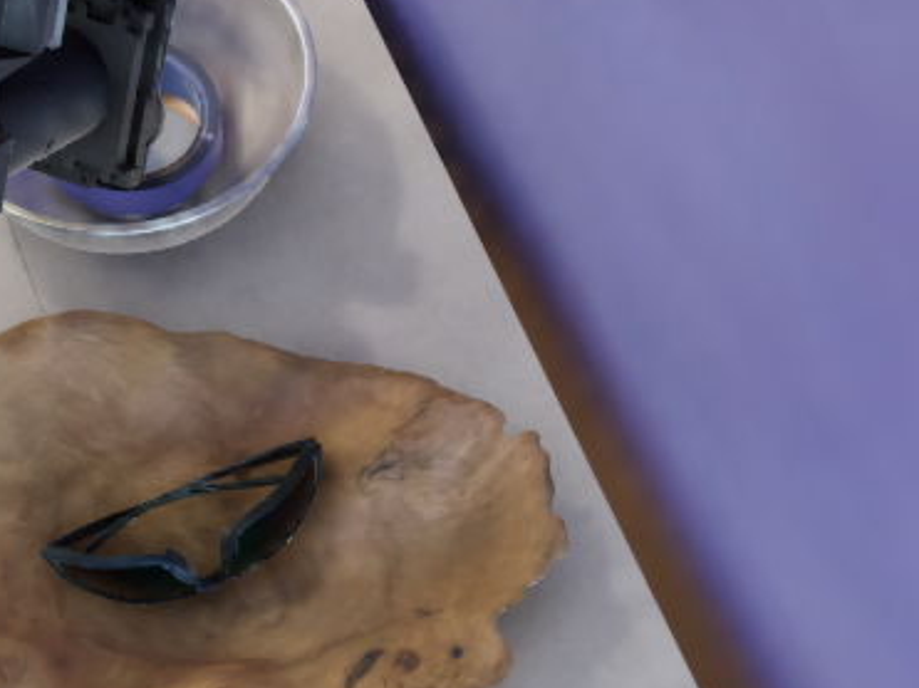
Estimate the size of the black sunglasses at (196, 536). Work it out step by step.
Actual size ~ 12.1 cm
Endpoints: (77, 586), (319, 486)
Apparent size = sqrt((319 - 77)**2 + (586 - 486)**2) = 262 px
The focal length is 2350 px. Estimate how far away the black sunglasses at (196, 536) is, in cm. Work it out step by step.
Distance from the camera = focal length * actual size / apparent size = 2350 * 12.1 / 262 = 108.5 cm
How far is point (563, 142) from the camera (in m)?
1.110
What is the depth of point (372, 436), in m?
1.110
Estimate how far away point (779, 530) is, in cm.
101.5
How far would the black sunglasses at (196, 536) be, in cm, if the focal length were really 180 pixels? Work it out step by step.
Distance from the camera = focal length * actual size / apparent size = 180 * 12.1 / 262 = 8.3 cm
